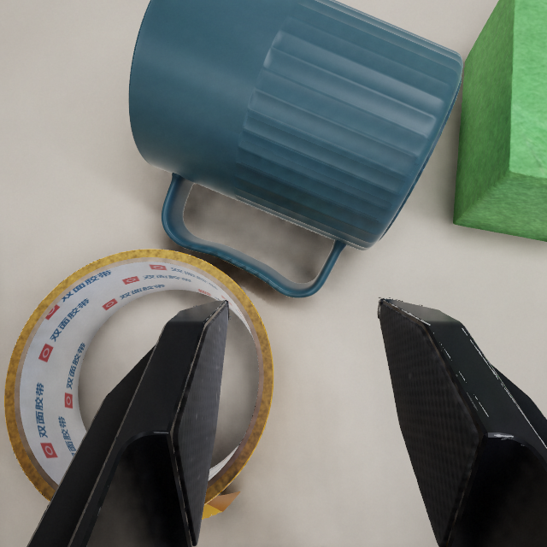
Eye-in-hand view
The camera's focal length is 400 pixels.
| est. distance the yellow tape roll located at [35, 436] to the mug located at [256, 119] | 12.3 centimetres |
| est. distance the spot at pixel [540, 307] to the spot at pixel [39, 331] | 20.1 centimetres |
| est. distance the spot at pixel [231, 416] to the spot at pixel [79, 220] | 11.4 centimetres |
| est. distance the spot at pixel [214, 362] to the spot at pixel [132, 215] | 12.9 centimetres |
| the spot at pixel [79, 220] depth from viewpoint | 18.9 centimetres |
